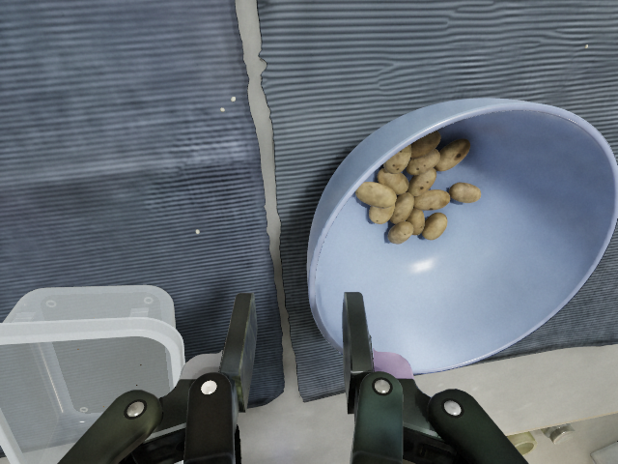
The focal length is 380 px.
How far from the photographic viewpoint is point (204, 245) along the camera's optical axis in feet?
0.77

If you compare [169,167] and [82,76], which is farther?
[169,167]

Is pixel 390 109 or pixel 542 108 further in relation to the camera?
pixel 390 109

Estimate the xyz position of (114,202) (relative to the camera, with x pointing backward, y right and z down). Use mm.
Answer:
(-209, -106, -16)

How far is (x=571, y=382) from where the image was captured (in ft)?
1.34

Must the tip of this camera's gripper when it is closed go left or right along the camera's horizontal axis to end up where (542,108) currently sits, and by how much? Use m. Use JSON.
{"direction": "right", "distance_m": 0.090}

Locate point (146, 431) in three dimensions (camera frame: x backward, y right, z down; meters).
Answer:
(-0.100, -0.042, 0.052)

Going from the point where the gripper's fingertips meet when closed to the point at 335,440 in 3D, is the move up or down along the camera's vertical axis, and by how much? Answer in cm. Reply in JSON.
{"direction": "down", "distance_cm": 17.8}

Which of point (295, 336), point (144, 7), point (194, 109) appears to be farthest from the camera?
point (295, 336)

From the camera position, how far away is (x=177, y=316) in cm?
26.0

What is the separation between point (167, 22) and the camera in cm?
17.0

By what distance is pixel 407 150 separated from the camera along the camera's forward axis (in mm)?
202

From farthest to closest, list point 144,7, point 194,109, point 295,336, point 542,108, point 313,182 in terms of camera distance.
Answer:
point 295,336, point 313,182, point 194,109, point 144,7, point 542,108

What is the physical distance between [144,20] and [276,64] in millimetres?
60

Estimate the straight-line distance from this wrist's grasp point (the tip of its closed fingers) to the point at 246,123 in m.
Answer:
0.10

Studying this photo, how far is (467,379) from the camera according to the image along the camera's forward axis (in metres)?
0.37

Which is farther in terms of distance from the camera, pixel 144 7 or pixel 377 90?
pixel 377 90

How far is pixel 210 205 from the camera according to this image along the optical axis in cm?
22.1

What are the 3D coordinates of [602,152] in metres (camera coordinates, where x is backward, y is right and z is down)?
(-0.161, 0.122, -0.033)

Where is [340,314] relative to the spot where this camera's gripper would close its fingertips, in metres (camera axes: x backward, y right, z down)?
(-0.062, 0.021, 0.015)

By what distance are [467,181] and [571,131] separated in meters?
0.07

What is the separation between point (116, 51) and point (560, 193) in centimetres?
22.9

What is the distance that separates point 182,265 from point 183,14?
0.452ft

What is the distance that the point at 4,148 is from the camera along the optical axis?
0.18 metres

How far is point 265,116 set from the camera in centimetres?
20.2

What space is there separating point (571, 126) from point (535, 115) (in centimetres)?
1.5
